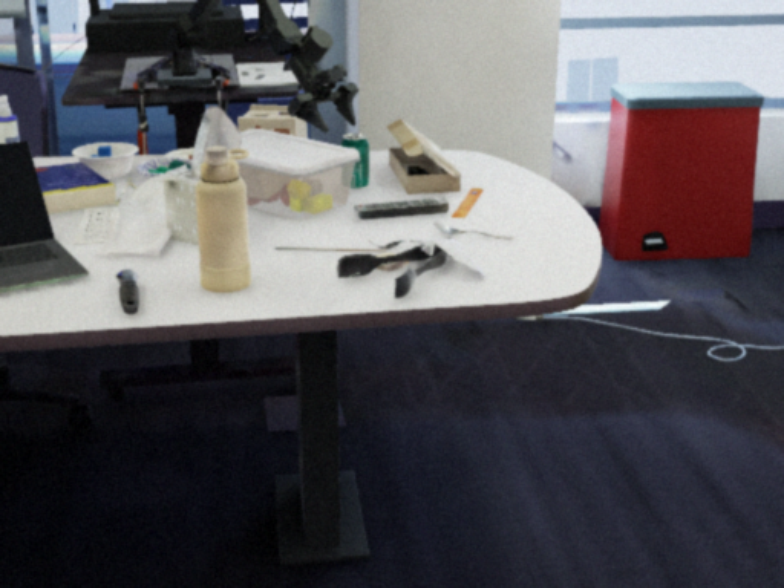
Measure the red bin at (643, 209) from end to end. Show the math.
True size ≈ 66.6 cm
Opposite edges: (673, 258), (688, 82)
Apparent size = √((688 − 673)² + (258 − 82)²) = 177 px
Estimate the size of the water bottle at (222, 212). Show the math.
True size ≈ 26.2 cm
Opposite edges: (222, 147), (224, 292)
Apparent size = √((224 − 222)² + (292 − 147)²) = 145 px
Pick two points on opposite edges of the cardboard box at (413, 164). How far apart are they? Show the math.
True size ≈ 12.4 cm
Opposite edges: (396, 176), (439, 147)
Apparent size = √((439 − 396)² + (176 − 147)²) = 52 px
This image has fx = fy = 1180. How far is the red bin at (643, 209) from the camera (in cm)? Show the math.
Distance = focal length × true size ÷ apparent size = 1180 × 66.6 ÷ 177 = 444.0 cm
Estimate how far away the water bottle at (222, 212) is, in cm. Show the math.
Distance = focal length × true size ÷ apparent size = 1180 × 26.2 ÷ 145 = 213.2 cm
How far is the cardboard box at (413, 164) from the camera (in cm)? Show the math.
Distance = focal length × true size ÷ apparent size = 1180 × 12.4 ÷ 52 = 281.4 cm
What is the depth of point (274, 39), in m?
2.769
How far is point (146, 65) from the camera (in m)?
3.337
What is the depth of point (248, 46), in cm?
368.8
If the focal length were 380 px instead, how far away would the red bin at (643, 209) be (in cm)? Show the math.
Distance = focal length × true size ÷ apparent size = 380 × 66.6 ÷ 177 = 143.0 cm
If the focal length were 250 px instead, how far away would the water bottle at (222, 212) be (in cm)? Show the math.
Distance = focal length × true size ÷ apparent size = 250 × 26.2 ÷ 145 = 45.2 cm
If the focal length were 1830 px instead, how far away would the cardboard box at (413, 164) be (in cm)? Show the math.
Distance = focal length × true size ÷ apparent size = 1830 × 12.4 ÷ 52 = 436.4 cm
